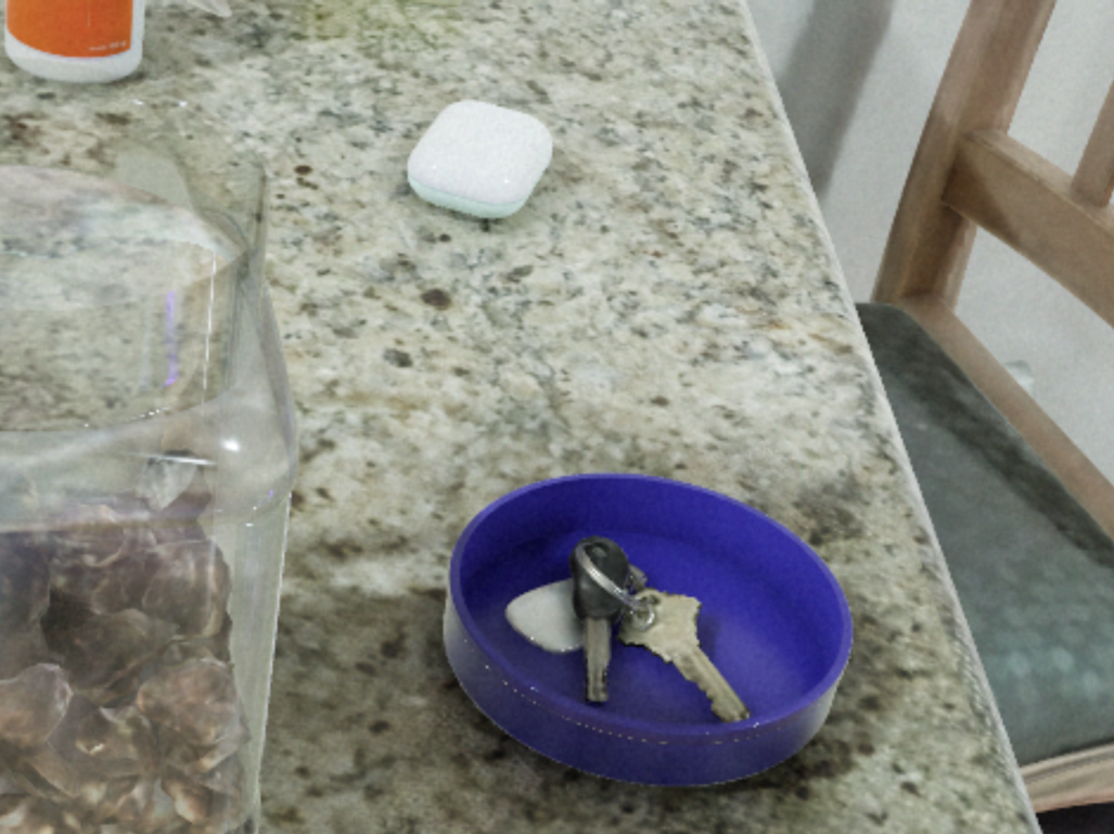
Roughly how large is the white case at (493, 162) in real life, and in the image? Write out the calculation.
Actual span ≈ 4.6 cm
Endpoints: (419, 142), (540, 175)
Apparent span = sqrt((540 - 419)^2 + (175 - 142)^2) = 125 px
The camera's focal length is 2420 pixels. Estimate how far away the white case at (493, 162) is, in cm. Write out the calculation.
Distance from the camera = focal length * actual span / apparent span = 2420 * 4.6 / 125 = 89.1 cm
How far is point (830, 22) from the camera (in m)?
1.618
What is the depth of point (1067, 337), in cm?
180.3
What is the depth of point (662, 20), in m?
1.035
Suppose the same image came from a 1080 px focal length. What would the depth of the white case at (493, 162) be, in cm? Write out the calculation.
Distance from the camera = focal length * actual span / apparent span = 1080 * 4.6 / 125 = 39.7 cm
